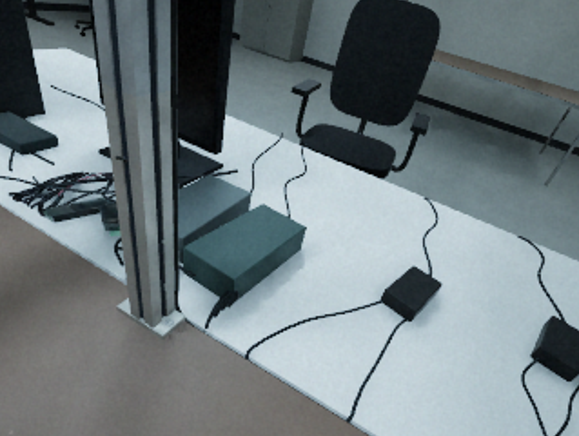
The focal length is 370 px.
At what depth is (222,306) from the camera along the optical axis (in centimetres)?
50.5

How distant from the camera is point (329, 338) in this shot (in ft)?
1.70

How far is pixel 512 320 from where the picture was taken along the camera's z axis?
633mm

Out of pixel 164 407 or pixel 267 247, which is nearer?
pixel 164 407

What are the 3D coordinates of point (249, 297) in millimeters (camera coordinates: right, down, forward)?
(-60, 132, 560)

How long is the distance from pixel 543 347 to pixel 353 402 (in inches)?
13.30

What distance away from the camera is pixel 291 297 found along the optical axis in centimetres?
57.7

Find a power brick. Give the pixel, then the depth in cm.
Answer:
[407,300], 57.8 cm

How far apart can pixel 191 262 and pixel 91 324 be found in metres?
0.15

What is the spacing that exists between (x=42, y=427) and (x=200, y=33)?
61.8 cm

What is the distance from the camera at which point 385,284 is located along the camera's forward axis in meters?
0.65

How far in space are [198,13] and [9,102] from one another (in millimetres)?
537

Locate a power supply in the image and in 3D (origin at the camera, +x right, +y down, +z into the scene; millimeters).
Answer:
[242, 264], at (-68, 78, 539)

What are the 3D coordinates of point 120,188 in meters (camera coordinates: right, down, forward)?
(-0.167, -0.023, 0.373)

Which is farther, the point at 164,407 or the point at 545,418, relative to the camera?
the point at 545,418

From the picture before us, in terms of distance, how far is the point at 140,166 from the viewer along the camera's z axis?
13.60 inches

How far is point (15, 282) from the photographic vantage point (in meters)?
0.50

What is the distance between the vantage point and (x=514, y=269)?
0.78 meters
